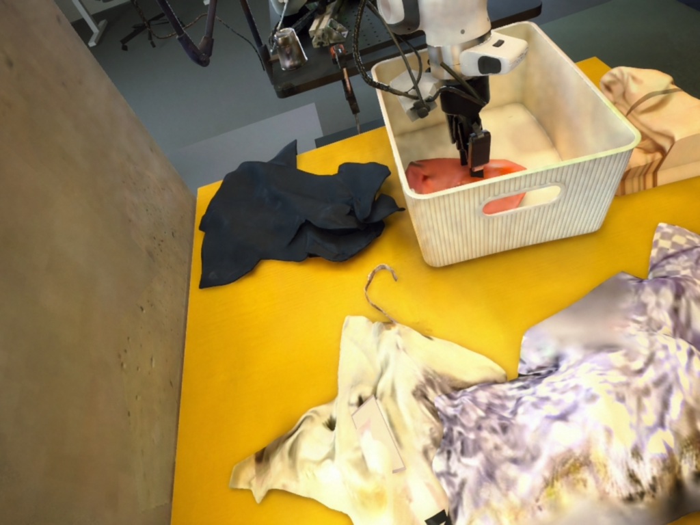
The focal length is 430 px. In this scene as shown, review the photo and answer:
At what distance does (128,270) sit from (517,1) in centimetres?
94.8

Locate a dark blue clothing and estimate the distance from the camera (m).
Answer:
(332, 219), 0.734 m

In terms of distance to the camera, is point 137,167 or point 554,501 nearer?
point 554,501

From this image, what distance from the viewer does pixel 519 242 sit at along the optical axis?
0.63 m

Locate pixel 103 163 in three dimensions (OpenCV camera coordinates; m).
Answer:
(-0.367, -0.148, 0.633)

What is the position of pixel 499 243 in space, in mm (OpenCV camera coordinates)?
(221, -28, 628)

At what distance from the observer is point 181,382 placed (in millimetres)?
651

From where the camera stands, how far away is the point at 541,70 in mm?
737

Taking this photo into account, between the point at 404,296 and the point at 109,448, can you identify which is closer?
the point at 109,448

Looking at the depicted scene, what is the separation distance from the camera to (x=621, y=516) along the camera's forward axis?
1.308ft

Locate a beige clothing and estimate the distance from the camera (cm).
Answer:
(359, 459), 47.7 cm

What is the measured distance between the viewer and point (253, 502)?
0.52 meters

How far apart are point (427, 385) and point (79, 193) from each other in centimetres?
51.2

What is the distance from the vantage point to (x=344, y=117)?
246.5 centimetres

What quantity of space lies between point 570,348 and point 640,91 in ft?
1.39

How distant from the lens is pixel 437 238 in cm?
60.1

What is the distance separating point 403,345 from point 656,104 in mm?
518

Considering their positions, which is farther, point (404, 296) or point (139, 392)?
point (404, 296)

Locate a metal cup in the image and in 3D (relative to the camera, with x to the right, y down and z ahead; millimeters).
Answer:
[287, 37], at (-138, -497, 941)

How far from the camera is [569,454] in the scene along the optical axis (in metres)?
0.42
